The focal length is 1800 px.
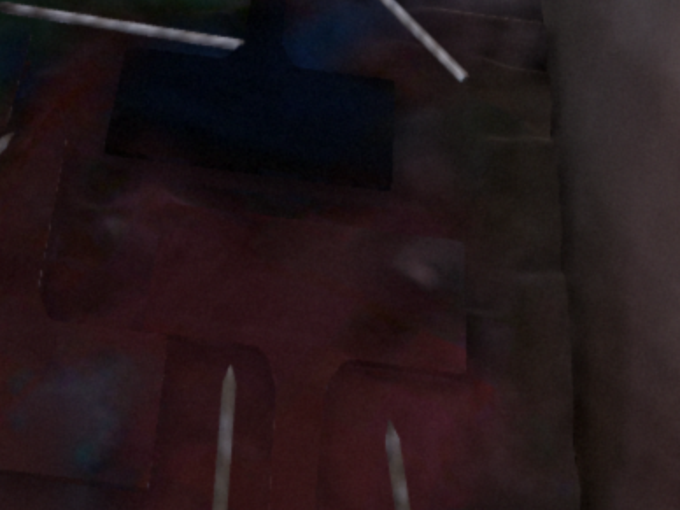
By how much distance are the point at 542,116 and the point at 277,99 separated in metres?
0.062

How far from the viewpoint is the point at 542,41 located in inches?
17.24

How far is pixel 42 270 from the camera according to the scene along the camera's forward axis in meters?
0.359

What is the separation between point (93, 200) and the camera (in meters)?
0.378

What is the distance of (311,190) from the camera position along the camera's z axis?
15.42 inches

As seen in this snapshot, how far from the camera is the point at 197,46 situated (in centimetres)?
42.3

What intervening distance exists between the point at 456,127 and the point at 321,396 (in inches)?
3.89

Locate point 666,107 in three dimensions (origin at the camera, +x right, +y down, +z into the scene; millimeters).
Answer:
(56, -25, 316)

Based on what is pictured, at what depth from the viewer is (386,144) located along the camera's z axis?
397mm

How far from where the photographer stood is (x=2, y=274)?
0.350 m

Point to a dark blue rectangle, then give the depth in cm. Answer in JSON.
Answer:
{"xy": [193, 100], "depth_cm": 39.9}

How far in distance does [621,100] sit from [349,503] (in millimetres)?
94

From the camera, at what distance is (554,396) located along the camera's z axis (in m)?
0.352

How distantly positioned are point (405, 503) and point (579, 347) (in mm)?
58

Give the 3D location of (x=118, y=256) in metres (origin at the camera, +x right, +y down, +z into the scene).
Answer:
(-0.045, 0.000, 0.367)
